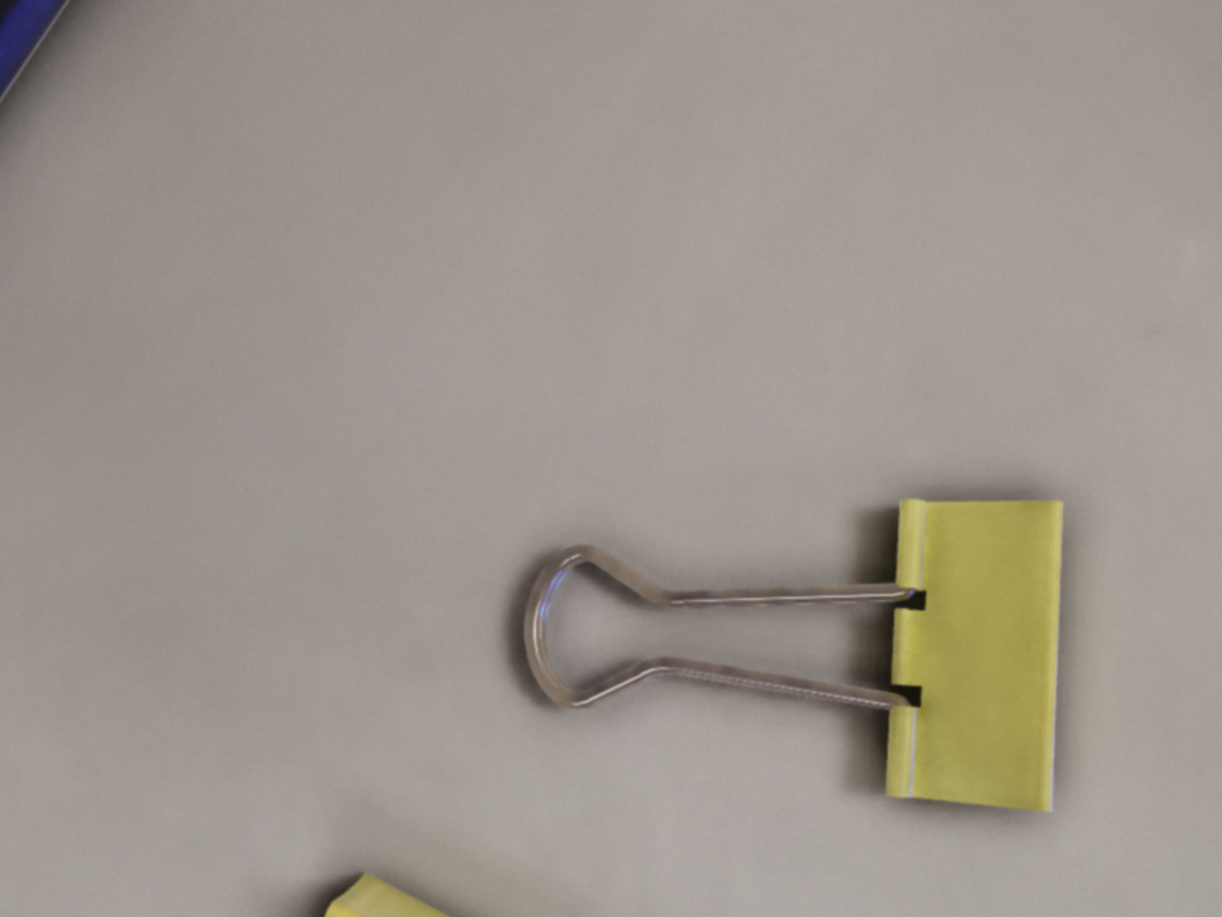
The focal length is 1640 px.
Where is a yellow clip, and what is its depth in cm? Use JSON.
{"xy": [989, 719], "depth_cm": 14.0}
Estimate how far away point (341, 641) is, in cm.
15.2
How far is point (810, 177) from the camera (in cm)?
15.5
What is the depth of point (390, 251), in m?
0.16
